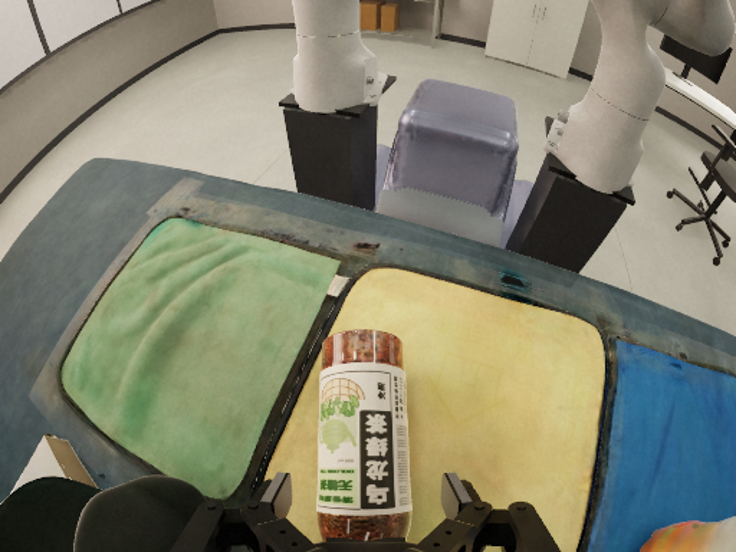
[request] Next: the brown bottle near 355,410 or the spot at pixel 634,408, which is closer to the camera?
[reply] The closer one is the brown bottle near 355,410.
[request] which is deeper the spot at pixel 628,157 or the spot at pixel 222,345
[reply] I'd go with the spot at pixel 628,157.
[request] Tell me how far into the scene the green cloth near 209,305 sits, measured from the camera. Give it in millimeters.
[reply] 322 mm.
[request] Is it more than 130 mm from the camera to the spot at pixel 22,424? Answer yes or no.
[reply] yes
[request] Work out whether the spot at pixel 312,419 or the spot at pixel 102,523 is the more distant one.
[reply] My answer is the spot at pixel 312,419.
